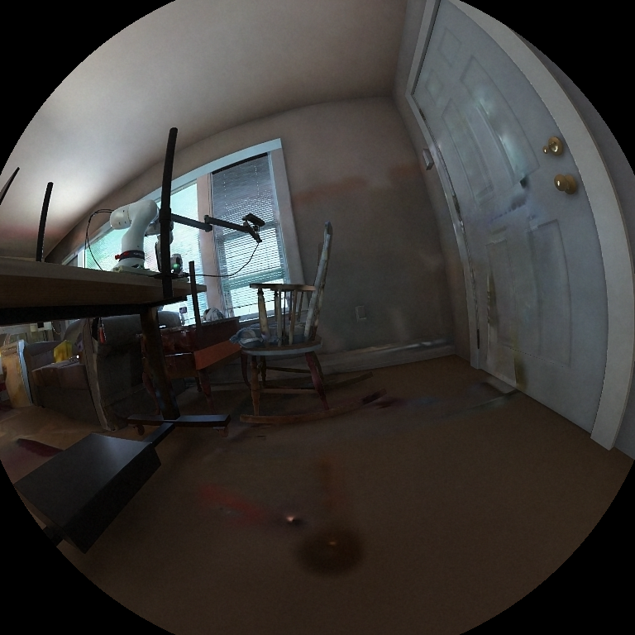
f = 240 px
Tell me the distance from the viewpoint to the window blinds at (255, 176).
The camera is separated from the window blinds at (255, 176) by 175.8cm.

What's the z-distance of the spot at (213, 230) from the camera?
In this image, the depth of the spot at (213, 230) is roughly 182.7cm.

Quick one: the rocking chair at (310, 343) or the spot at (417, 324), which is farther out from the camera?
Looking at the spot at (417, 324) and the rocking chair at (310, 343), the one further back is the spot at (417, 324).

